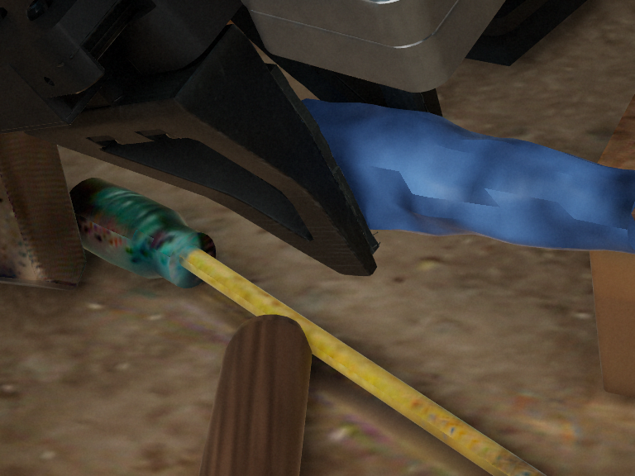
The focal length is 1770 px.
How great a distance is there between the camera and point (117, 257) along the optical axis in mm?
862

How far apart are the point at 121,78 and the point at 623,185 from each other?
0.102 meters

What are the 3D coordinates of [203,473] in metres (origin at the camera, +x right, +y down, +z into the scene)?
(-0.044, 0.092, 0.690)

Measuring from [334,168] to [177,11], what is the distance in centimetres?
5.8

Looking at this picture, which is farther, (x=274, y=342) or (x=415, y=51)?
(x=274, y=342)

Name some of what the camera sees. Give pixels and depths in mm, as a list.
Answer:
- long yellow screwdriver (153,251): 845 mm
- ball peen hammer (260,426): 702 mm

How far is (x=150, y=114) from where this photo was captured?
1.140ft

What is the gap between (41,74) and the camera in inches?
13.06

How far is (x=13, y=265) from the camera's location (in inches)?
32.68

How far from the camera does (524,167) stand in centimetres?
36.3

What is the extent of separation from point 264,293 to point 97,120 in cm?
43.8

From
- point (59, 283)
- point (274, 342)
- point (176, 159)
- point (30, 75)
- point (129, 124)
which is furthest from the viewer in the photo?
point (59, 283)

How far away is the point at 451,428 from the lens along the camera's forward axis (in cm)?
70.8

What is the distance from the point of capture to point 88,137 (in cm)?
38.0

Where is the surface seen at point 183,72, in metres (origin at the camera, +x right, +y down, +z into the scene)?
(-0.026, -0.032, 0.342)

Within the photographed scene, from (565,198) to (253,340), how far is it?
0.407 meters

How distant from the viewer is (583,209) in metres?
0.355

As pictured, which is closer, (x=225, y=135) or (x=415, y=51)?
(x=415, y=51)
